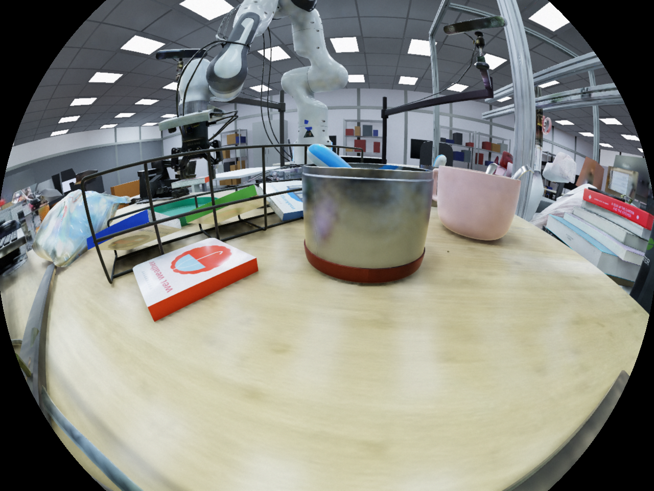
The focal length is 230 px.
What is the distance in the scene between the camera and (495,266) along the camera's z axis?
0.191 meters

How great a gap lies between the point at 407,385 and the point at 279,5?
89.1cm

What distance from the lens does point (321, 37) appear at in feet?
1.792

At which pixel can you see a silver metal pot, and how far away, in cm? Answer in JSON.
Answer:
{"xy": [358, 243], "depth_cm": 15.9}

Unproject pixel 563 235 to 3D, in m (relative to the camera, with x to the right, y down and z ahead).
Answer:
(0.542, -0.024, 0.317)

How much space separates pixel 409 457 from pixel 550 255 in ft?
1.063

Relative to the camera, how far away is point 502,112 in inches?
29.47

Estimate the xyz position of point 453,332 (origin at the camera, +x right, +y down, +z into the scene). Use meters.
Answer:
(0.078, 0.053, 0.117)

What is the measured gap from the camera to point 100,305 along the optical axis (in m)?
0.124

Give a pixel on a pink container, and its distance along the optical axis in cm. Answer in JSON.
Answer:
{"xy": [472, 206], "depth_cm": 23.5}

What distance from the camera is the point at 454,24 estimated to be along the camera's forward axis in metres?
0.302

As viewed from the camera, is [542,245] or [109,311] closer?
[109,311]

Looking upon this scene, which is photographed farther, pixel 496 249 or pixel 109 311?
pixel 496 249

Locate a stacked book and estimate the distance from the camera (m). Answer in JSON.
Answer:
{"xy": [583, 224], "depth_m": 0.271}

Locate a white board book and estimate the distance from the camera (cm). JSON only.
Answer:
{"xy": [180, 267], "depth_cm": 16.8}

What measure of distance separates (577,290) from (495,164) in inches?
9.09

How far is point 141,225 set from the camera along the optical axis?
0.165 metres

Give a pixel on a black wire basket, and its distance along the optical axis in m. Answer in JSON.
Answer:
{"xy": [147, 183], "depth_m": 0.159}

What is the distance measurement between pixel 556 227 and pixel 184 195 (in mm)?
1097

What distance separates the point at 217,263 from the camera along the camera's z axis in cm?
17.6

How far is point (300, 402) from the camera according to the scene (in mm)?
82

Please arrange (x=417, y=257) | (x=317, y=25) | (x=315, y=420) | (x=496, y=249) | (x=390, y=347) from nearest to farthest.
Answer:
(x=315, y=420)
(x=390, y=347)
(x=417, y=257)
(x=496, y=249)
(x=317, y=25)
